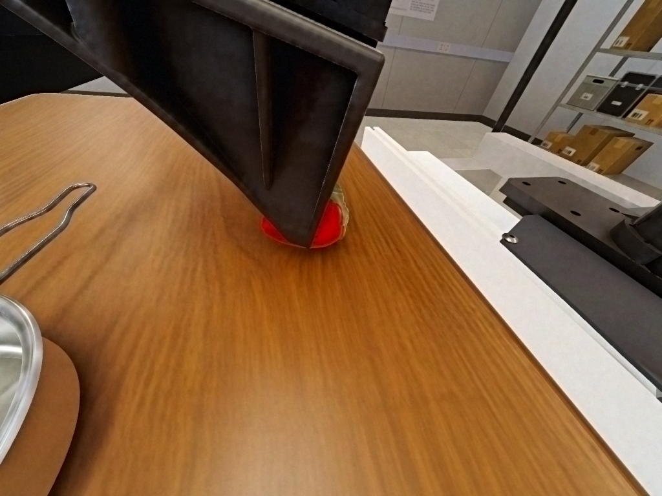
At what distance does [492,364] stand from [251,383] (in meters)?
0.10

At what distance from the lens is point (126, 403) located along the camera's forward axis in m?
0.07

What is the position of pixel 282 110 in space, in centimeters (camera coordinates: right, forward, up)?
(-1.4, 6.4, 4.0)

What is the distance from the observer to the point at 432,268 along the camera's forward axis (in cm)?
12.9

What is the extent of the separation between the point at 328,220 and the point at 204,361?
0.07m

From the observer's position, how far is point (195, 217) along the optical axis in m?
0.14

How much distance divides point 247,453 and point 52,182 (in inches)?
8.54

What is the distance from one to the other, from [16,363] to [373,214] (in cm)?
17.8

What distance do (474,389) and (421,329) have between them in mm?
28

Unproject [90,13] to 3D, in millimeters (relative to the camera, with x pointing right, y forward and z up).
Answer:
(-50, 45, 49)

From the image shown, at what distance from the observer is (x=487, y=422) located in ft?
0.26

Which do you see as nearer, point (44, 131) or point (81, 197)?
point (81, 197)

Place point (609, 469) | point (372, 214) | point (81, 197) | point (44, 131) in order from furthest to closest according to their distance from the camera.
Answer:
point (44, 131)
point (372, 214)
point (81, 197)
point (609, 469)

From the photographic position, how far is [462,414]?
3.11 inches

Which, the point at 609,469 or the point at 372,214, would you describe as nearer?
the point at 609,469

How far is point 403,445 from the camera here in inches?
2.80

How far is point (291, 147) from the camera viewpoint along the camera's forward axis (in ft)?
0.23

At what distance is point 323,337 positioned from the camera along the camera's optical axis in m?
0.09

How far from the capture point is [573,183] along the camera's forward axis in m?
0.18

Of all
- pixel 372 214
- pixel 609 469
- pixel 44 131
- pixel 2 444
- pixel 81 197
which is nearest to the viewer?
pixel 2 444

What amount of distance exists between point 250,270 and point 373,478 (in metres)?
0.09

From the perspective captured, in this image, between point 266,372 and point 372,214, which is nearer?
point 266,372

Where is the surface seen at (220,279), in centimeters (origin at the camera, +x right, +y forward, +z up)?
(-5.5, 10.9, -1.6)
